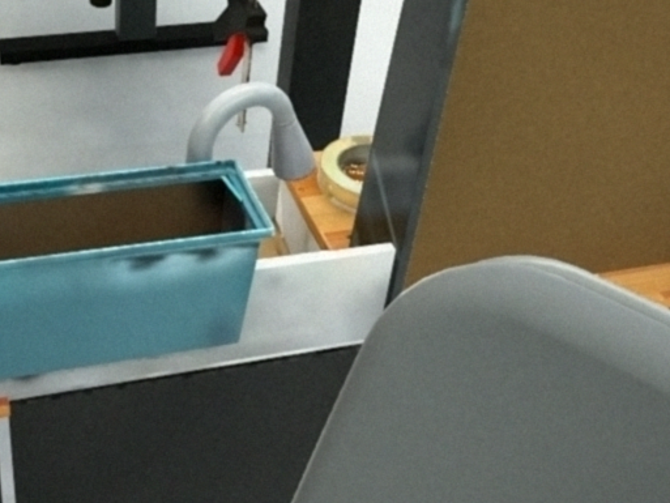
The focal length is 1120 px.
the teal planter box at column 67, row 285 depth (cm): 78.5
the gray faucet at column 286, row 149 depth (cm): 93.2
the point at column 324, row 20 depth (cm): 139.0
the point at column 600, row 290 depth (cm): 40.4
